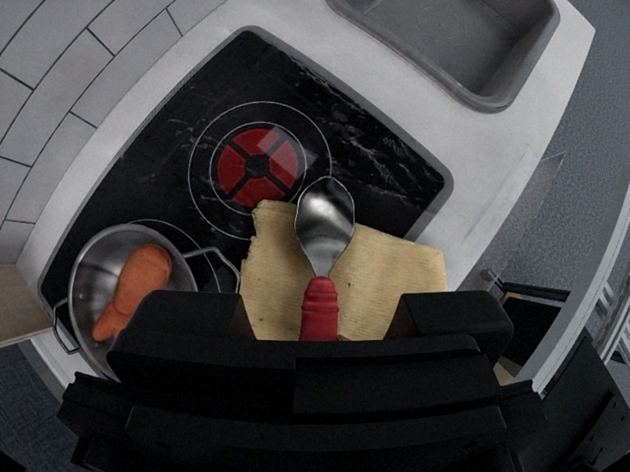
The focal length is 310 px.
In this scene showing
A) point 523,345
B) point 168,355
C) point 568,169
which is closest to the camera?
point 168,355

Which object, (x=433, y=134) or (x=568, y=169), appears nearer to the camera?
(x=433, y=134)

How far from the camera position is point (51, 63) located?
115mm

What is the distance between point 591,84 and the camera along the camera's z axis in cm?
87.8

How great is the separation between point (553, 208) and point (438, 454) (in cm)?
115.2

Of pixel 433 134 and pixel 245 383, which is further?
pixel 433 134

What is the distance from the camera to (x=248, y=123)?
0.610 feet

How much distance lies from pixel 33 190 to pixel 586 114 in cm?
159.7

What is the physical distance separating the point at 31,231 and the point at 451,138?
1.120ft

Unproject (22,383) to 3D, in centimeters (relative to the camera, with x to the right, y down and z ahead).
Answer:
(-30.7, 15.4, 19.2)

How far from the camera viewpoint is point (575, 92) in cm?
87.2

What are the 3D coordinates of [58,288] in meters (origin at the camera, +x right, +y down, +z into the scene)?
(-0.198, 0.040, 0.178)

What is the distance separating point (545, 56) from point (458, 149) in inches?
6.32

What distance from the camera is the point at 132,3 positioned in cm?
13.3

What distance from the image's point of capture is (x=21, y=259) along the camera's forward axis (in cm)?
18.3

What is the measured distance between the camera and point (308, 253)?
6.42 inches

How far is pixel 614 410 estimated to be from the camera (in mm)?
166
